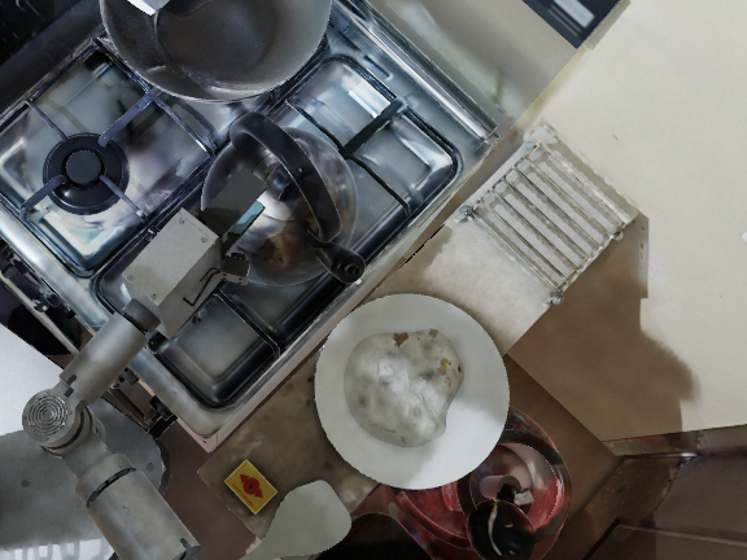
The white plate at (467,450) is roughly 9 inches across.
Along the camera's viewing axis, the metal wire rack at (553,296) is 41 inches out.
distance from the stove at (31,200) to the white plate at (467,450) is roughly 24 inches
